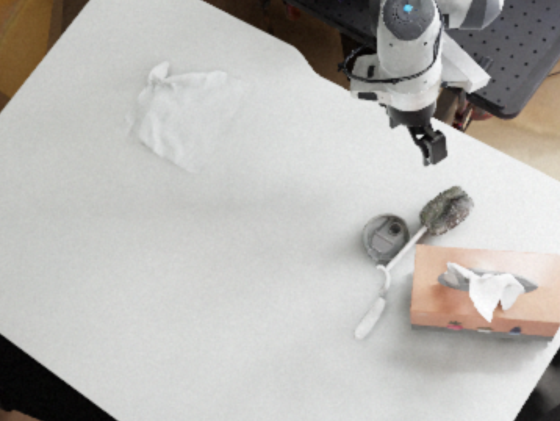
[request] How far away does the white tissue at [191, 130] sit from the point where this was shot in m? Digits only.
[reply] 1.75
[request] how far is the surface at [293, 138] from the white tissue at [191, 130] in real life
(in m) Digits only.
[reply] 0.21
[request] Estimate the distance from the camera to the scrubber at [445, 208]. (in m) Digits only.
[reply] 1.55
[request] Are the camera and the surface at [515, 111] less than 4 metres apart?
[reply] yes
[request] What's the camera depth reading for the surface at [175, 80] in m? Digits only.
[reply] 1.78
[request] Quick one: depth of the surface at [77, 320] in m? Digits only.
[reply] 1.63
[request] Estimate the camera's range to the surface at [293, 138]. (in m) Digits only.
[reply] 1.70
